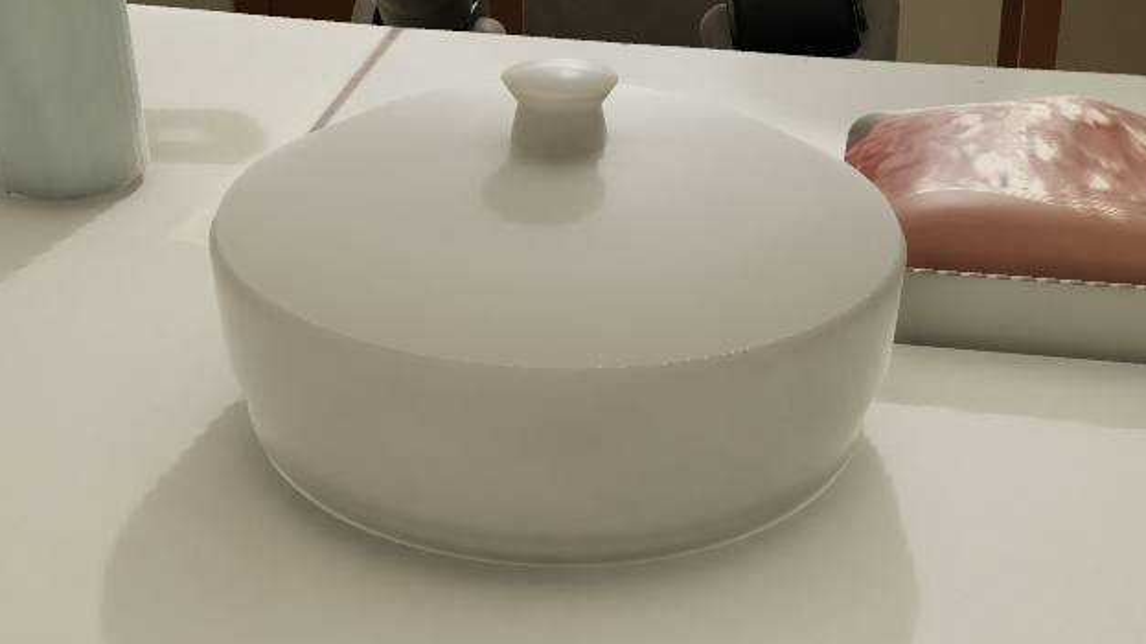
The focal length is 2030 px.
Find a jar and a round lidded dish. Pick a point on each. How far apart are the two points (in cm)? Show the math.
Jar: pixel (74, 91), depth ≈ 61.2 cm
Round lidded dish: pixel (598, 488), depth ≈ 42.6 cm
Offset across the image ≈ 18.1 cm
Depth offset = 61.2 - 42.6 = 18.6 cm
Straight-line distance = sqrt(offset across the image^2 + depth offset^2) = sqrt(18.1^2 + 18.6^2) = 26.0 cm
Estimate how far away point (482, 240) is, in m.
0.442
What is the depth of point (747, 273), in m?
0.440
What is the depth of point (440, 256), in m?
0.436
